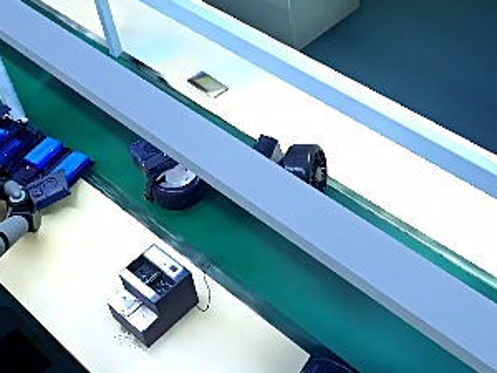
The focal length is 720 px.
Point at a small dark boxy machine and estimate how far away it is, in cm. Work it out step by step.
Location: (149, 312)
Opposite edges: (119, 323), (183, 265)
Size in pixels = √((183 - 119)² + (323 - 265)²) = 86 px
True size ≈ 20.4 cm
Depth = focal length × true size / size in pixels = 720 × 20.4 / 86 = 170.8 cm
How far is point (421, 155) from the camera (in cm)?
150.5
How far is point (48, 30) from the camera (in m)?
1.208
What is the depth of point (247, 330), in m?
1.673
